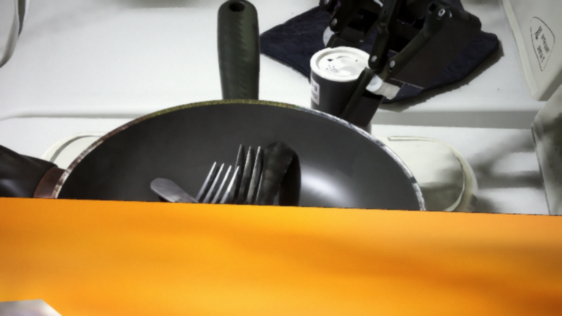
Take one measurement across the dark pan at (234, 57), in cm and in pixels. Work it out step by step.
Real span ≈ 2.8 cm
Edge pixels: (217, 50), (259, 50)
Span in the image = 259 - 217 = 42 px
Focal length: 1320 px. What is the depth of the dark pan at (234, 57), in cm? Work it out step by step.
Distance from the camera = focal length * real span / span in the image = 1320 * 2.8 / 42 = 88.0 cm
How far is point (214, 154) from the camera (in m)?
0.797
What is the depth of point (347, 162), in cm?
77.9
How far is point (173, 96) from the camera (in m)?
1.064
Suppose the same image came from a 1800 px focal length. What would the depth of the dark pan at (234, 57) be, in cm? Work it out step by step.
Distance from the camera = focal length * real span / span in the image = 1800 * 2.8 / 42 = 120.0 cm
